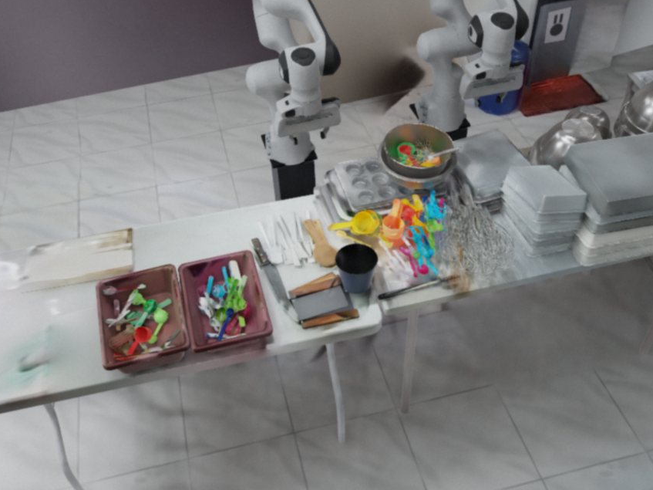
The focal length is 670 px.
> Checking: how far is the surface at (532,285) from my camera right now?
Estimated at 2.98 m.
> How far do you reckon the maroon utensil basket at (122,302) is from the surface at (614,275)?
Just about 2.14 m.
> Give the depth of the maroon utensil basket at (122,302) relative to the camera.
About 2.02 m from the camera.
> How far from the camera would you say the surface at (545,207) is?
I'd say 1.96 m.
